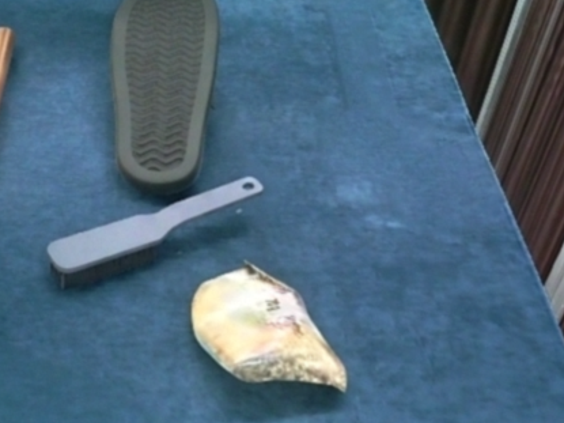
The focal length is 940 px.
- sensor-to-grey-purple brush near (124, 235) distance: 83 centimetres
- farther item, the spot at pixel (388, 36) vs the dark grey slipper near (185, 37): The spot at pixel (388, 36)
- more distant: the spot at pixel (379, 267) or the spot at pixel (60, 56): The spot at pixel (60, 56)
